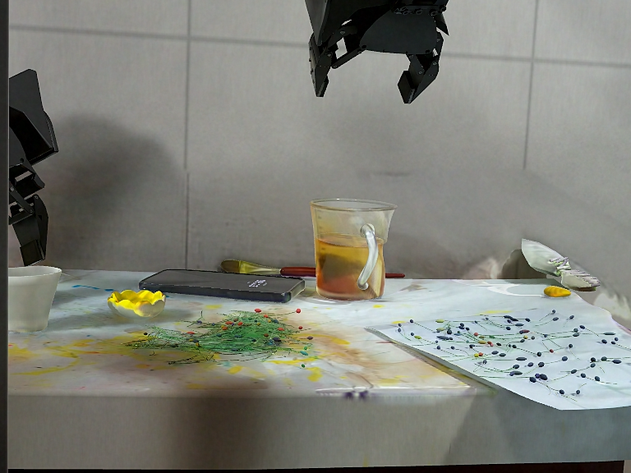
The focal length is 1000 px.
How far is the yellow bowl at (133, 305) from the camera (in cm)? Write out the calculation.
True size: about 5.1 cm
Opposite edges: (107, 305), (165, 305)
Size in the image = 165 - 107 = 58 px
Distance from the camera = focal length * true size / size in the image = 1000 * 5.1 / 58 = 87.9 cm
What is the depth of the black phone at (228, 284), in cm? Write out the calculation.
True size: about 16.9 cm
Opposite edges: (144, 278), (301, 291)
Size in the image = sqrt((301 - 144)^2 + (291 - 278)^2) = 158 px
Distance from the camera = focal length * true size / size in the image = 1000 * 16.9 / 158 = 107.0 cm
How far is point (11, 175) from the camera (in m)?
1.010
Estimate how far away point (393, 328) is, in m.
0.943
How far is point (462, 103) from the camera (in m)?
1.182
